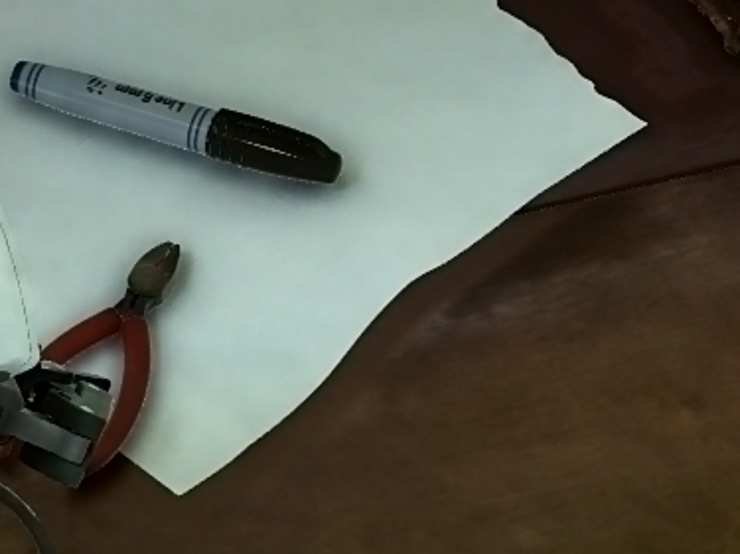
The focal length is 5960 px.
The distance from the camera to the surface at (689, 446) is 2.2 m.
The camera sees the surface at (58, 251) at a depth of 2.3 m.
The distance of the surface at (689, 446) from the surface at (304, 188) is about 0.2 m.
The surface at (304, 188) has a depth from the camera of 2.3 m.
